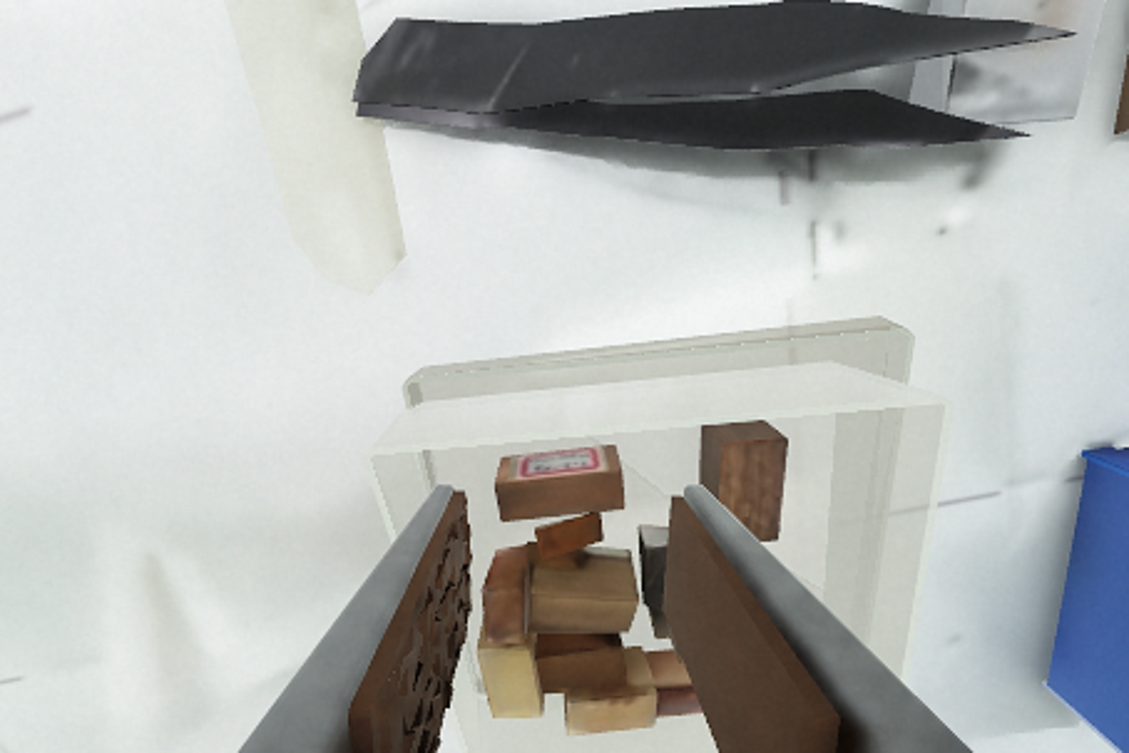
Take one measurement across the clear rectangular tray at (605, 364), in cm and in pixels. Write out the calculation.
Actual size ≈ 13.3 cm
Endpoints: (413, 374), (915, 349)
Size in the image = √((915 − 413)² + (374 − 349)²) = 503 px
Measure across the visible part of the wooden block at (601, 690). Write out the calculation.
Actual size ≈ 2.8 cm
Endpoints: (565, 695), (653, 685)
Size in the image = √((653 − 565)² + (695 − 685)²) = 89 px
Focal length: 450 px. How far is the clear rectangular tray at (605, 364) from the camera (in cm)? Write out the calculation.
Distance = focal length × actual size ÷ size in the image = 450 × 13.3 ÷ 503 = 11.9 cm
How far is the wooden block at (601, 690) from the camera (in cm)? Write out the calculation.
Distance = focal length × actual size ÷ size in the image = 450 × 2.8 ÷ 89 = 14.2 cm
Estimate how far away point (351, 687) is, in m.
0.040
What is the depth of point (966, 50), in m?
0.086
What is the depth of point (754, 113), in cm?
9.4
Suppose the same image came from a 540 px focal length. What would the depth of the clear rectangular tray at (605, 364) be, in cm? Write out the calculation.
Distance = focal length × actual size ÷ size in the image = 540 × 13.3 ÷ 503 = 14.3 cm
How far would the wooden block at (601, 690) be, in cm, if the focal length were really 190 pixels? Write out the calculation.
Distance = focal length × actual size ÷ size in the image = 190 × 2.8 ÷ 89 = 6.0 cm
